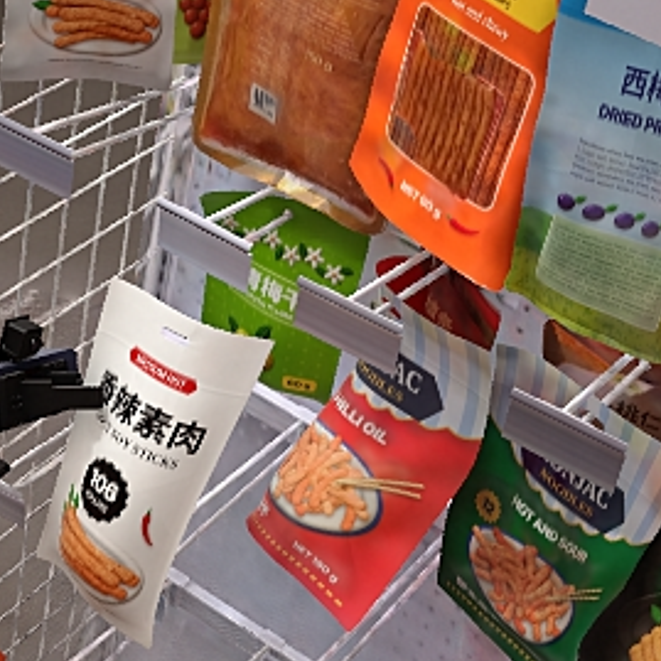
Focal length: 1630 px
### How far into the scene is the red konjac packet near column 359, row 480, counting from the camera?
46.3 inches

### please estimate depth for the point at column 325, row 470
46.6 inches

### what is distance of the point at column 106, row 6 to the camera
45.4 inches

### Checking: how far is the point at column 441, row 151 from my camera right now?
41.4 inches

